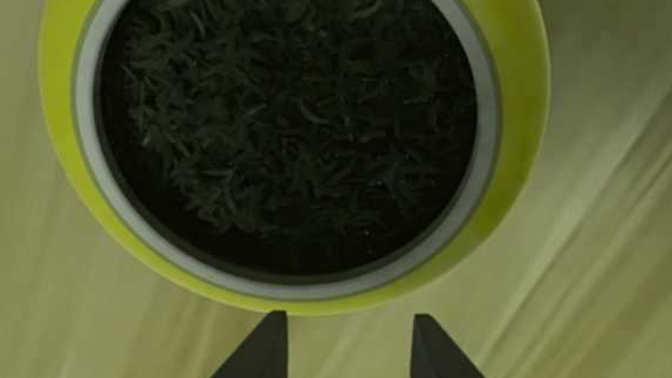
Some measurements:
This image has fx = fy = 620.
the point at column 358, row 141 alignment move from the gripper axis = 0.2 centimetres to the right; 1.1 centimetres up
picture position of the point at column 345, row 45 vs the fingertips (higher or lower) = higher
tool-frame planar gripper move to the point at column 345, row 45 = 0.2 centimetres to the left; 4.0 centimetres up
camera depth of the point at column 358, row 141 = 16.6 centimetres
